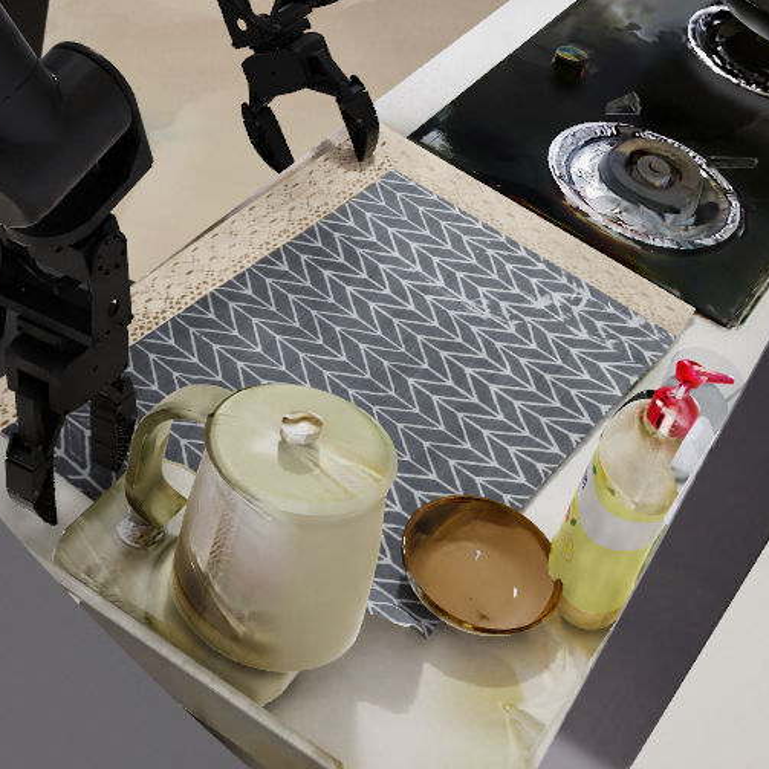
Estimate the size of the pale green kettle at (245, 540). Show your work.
True size ≈ 20.4 cm
Edge pixels: (221, 652), (280, 383)
Size in pixels = √((280 − 221)² + (652 − 383)²) = 275 px
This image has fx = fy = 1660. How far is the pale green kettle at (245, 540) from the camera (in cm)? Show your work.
Distance = focal length × true size ÷ size in pixels = 1660 × 20.4 ÷ 275 = 123.1 cm
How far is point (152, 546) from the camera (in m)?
1.301
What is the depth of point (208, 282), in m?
1.587
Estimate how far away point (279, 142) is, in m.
1.856
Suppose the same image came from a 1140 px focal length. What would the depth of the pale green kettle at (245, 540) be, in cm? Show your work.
Distance = focal length × true size ÷ size in pixels = 1140 × 20.4 ÷ 275 = 84.6 cm
